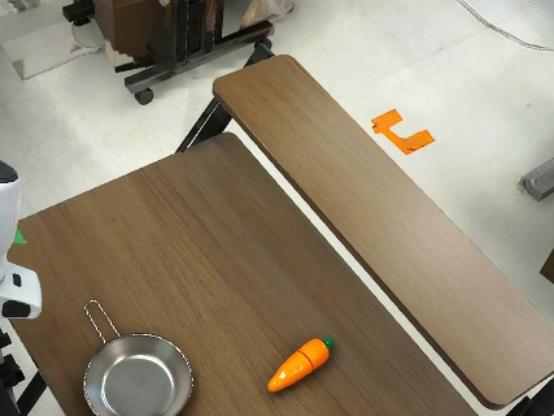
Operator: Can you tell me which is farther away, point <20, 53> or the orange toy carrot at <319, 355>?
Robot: point <20, 53>
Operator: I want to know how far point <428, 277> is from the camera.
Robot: 1.16 metres
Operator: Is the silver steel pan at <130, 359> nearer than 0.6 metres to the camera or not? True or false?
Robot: false
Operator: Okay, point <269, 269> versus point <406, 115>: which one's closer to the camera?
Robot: point <269, 269>
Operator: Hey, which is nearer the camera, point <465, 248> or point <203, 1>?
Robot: point <465, 248>
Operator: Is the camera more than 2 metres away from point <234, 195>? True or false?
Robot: false
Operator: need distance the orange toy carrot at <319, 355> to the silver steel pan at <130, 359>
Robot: 0.25 metres
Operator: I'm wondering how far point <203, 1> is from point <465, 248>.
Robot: 1.32 metres
